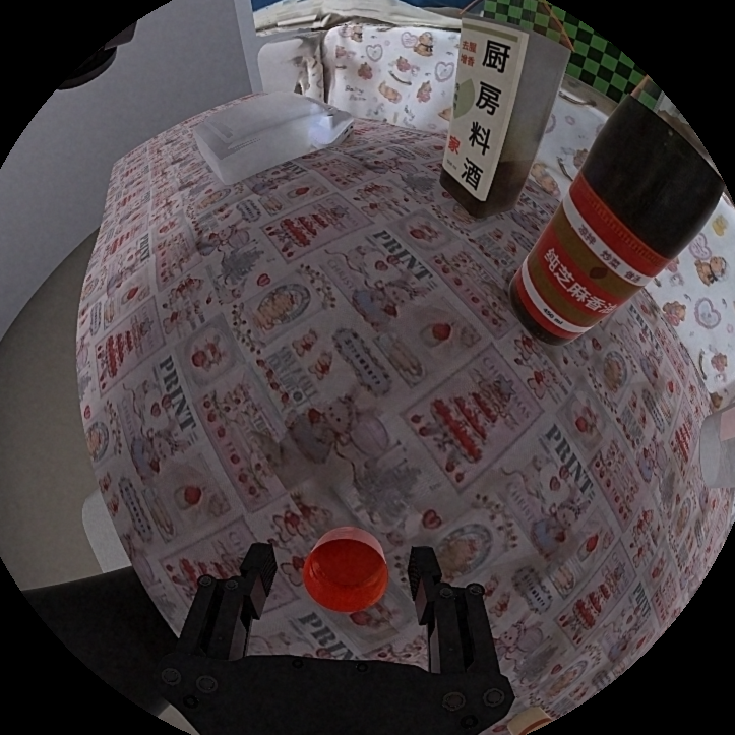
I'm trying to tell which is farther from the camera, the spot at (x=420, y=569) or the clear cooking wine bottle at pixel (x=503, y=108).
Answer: the clear cooking wine bottle at pixel (x=503, y=108)
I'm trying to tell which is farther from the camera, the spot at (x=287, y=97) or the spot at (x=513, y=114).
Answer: the spot at (x=287, y=97)
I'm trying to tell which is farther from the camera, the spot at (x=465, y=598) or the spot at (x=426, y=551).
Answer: the spot at (x=426, y=551)
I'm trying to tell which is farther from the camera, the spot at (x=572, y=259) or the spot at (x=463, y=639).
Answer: the spot at (x=572, y=259)
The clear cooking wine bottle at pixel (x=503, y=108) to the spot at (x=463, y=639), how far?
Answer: 10.4 inches
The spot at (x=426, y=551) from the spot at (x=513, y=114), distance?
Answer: 9.6 inches
